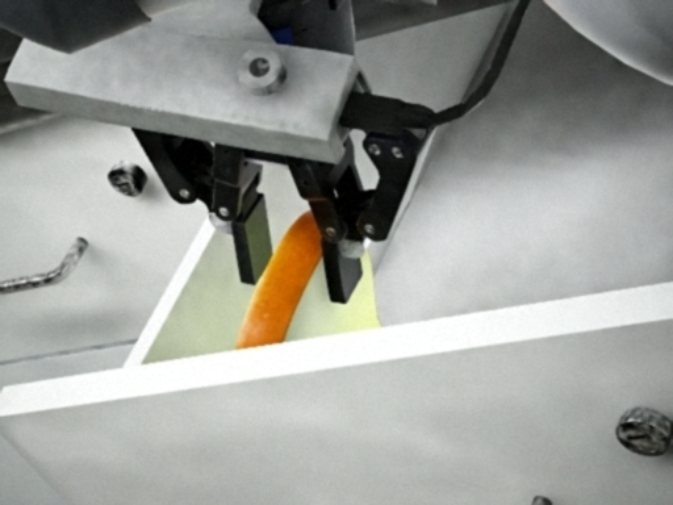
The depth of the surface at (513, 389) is 0.910 metres.
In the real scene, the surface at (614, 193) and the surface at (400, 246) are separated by 0.128 metres, point to point.
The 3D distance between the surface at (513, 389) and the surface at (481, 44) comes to 0.458 metres.
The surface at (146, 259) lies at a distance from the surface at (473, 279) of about 0.225 metres.
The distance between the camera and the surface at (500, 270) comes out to 1.176 metres.
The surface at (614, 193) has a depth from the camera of 1.167 metres.
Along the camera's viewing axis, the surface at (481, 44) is 1.336 metres out.
